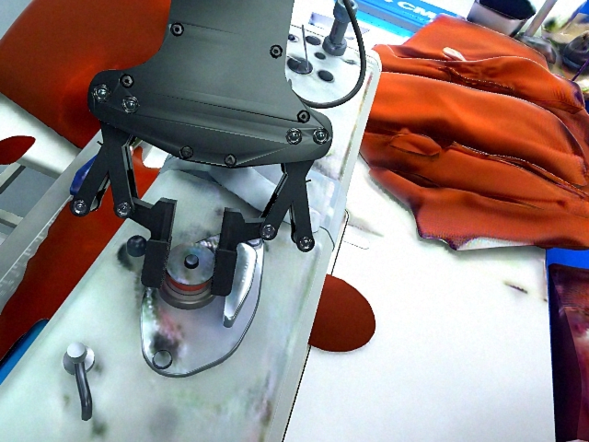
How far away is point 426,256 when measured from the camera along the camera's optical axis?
1.837 feet

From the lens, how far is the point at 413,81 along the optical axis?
0.650m

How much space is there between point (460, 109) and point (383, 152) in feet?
0.350

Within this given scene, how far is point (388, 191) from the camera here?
1.967 feet

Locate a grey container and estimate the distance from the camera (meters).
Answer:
[515, 25], 0.883 meters

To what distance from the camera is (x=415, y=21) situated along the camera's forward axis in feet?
2.854

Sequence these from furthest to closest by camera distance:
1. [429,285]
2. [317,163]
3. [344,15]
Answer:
1. [429,285]
2. [344,15]
3. [317,163]

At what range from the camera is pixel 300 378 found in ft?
1.454

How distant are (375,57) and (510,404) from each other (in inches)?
13.47

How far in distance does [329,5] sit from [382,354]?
60.2cm

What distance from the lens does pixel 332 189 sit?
28.0 centimetres

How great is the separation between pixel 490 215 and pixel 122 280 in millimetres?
472

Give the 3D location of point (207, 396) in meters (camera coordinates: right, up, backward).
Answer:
(-0.034, -0.068, -0.197)

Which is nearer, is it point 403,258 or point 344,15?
point 344,15

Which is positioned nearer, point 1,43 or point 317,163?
point 317,163

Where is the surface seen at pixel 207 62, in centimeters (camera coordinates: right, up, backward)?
(-3.1, 5.7, -18.2)

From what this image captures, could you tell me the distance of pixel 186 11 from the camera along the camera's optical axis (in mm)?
179

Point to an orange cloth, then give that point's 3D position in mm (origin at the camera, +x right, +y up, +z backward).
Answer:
(531, 216), at (276, 5, -589)

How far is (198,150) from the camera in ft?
0.612
